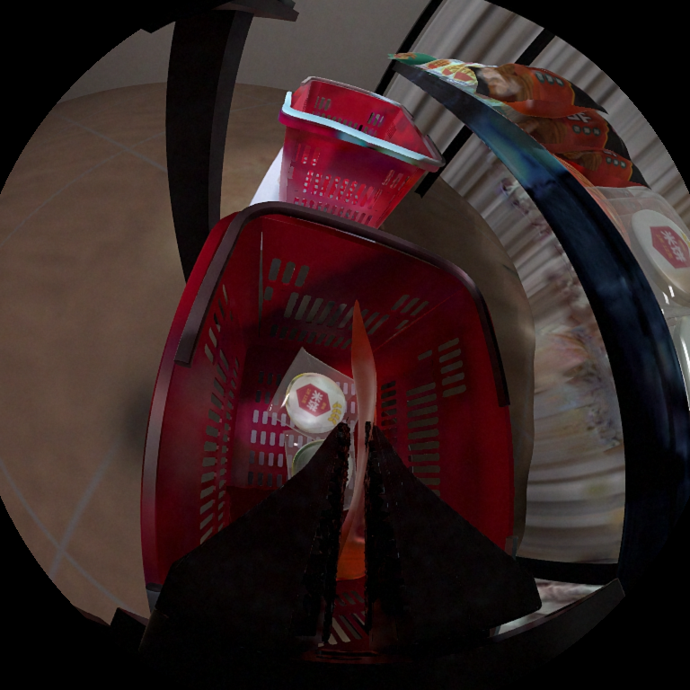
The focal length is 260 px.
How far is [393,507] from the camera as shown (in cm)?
4.2

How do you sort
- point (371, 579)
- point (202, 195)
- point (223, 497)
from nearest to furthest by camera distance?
point (371, 579) < point (202, 195) < point (223, 497)

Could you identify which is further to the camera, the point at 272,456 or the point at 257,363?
the point at 257,363

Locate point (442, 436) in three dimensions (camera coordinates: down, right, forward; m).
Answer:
(0.089, 0.096, 0.232)

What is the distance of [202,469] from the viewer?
0.15 meters

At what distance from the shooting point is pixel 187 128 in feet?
0.41

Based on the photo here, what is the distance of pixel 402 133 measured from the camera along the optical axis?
1.268ft

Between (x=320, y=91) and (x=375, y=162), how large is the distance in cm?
35.2

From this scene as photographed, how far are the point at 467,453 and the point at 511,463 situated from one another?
0.04 metres

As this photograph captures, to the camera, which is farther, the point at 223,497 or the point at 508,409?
the point at 223,497

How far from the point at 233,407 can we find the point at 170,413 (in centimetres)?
16.8

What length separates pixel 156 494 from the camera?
0.262 ft

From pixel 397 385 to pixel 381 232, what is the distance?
18.7 cm

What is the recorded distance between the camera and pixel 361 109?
0.43 meters

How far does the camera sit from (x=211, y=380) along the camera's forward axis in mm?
171

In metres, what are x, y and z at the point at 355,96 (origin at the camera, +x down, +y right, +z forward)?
(-0.564, 0.023, 0.397)

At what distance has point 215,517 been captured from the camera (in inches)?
6.81
